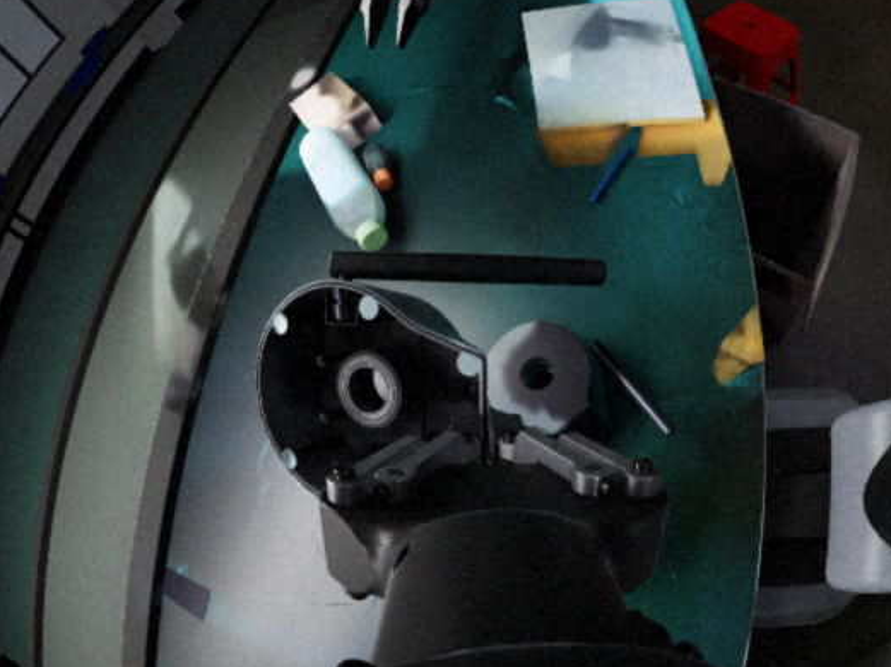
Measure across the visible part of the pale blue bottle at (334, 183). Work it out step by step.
Real span ≈ 7.6 cm
Endpoints: (318, 193), (362, 168)
Apparent span = √((362 - 318)² + (193 - 168)²) = 51 px
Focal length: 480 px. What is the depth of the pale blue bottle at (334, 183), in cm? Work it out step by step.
Depth = focal length × real span / apparent span = 480 × 7.6 / 51 = 71.5 cm
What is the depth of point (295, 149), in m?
0.89
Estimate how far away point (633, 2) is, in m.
0.75
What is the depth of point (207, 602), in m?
0.52
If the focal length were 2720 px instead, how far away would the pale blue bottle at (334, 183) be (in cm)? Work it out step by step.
Depth = focal length × real span / apparent span = 2720 × 7.6 / 51 = 405.3 cm
